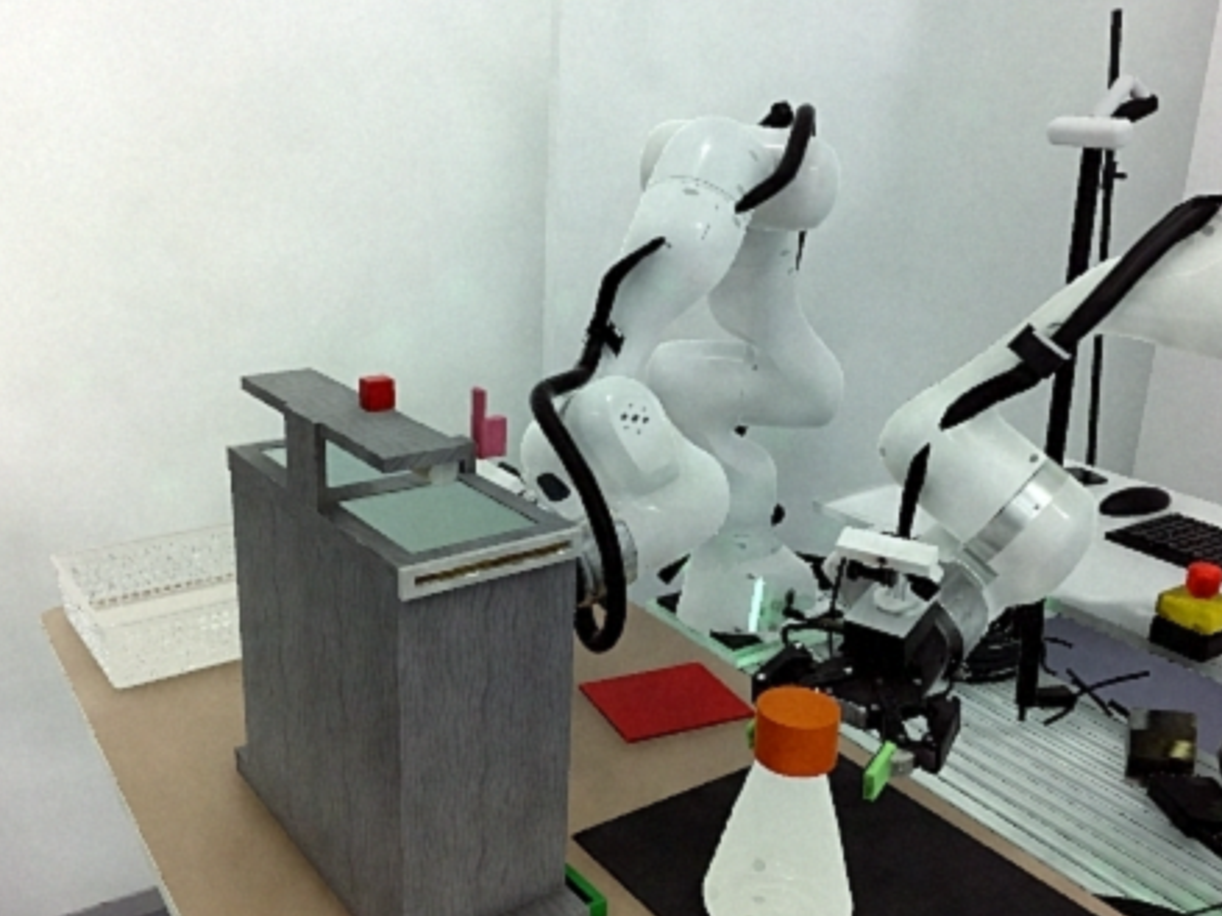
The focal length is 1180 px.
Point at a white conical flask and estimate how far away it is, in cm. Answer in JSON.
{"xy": [789, 870], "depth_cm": 79.9}
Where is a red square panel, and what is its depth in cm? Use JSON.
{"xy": [675, 691], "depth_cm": 116.9}
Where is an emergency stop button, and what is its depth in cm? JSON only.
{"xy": [1206, 627], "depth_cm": 141.5}
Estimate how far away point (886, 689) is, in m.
0.869
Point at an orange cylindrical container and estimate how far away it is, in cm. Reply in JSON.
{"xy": [786, 716], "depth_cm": 79.2}
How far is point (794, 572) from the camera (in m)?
1.618
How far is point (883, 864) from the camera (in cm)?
91.9
